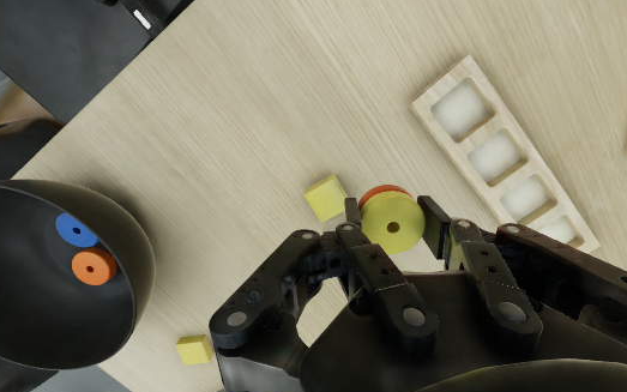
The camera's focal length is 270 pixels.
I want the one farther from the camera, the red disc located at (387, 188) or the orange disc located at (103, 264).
orange disc

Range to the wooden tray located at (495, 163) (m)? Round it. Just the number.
0.22

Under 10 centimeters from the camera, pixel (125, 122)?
No

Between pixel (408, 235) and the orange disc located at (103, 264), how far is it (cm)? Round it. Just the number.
29

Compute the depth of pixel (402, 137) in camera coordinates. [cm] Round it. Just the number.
23

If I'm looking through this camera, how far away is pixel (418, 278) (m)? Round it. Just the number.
0.09

